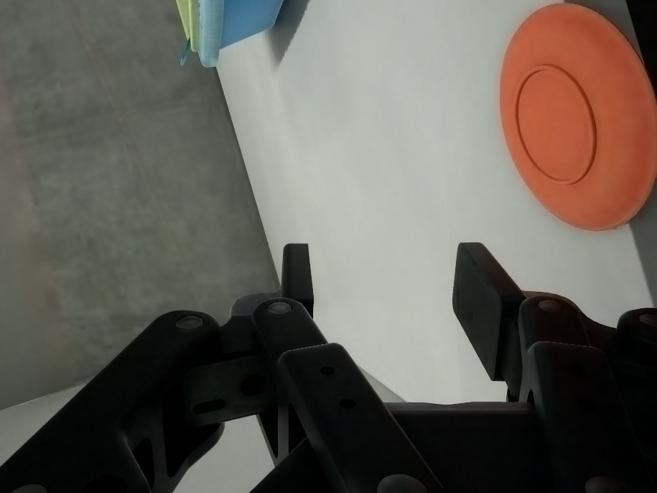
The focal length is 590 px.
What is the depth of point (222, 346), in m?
0.120
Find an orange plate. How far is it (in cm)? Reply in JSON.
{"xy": [577, 147], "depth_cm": 24.1}
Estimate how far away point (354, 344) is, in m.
0.812
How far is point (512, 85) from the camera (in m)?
0.271
